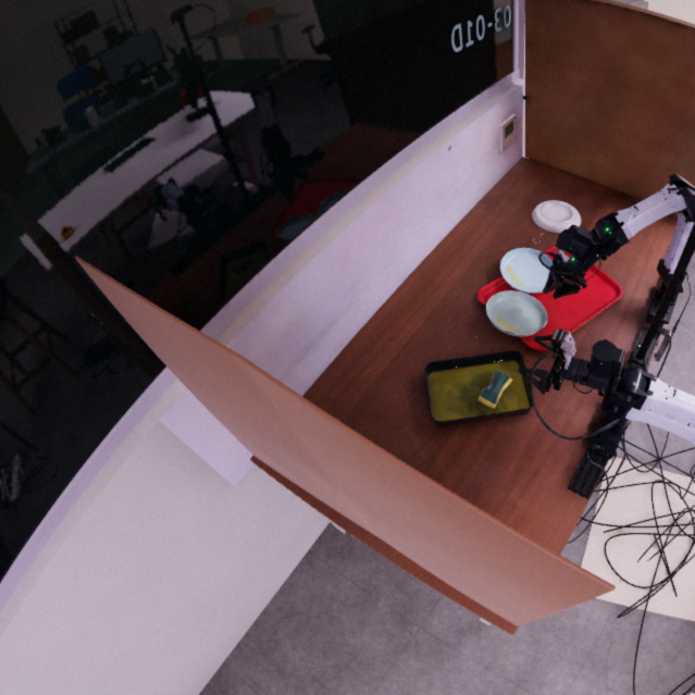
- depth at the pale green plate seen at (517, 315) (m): 1.32
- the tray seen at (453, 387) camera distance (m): 1.23
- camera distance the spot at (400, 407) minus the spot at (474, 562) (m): 0.76
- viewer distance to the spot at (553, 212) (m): 1.56
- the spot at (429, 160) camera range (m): 1.33
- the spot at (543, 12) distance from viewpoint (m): 1.26
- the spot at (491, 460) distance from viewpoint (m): 1.10
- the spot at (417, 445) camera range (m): 1.17
